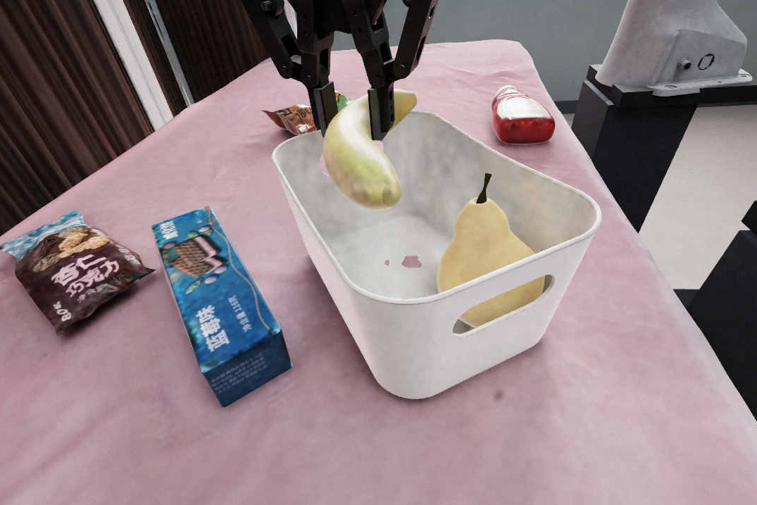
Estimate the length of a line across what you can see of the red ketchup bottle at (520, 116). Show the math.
Actual size ~ 8.2 cm
Opposite edges: (492, 116), (552, 116)
Size in pixels = 552 - 492 = 60 px
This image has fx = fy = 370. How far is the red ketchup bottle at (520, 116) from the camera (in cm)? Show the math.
Distance = focal length * actual size / size in pixels = 370 * 8.2 / 60 = 50.6 cm
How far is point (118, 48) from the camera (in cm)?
73.8
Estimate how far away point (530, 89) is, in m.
0.709
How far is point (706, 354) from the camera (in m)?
0.267
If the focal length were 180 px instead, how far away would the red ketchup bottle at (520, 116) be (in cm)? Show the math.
Distance = focal length * actual size / size in pixels = 180 * 8.2 / 60 = 24.6 cm
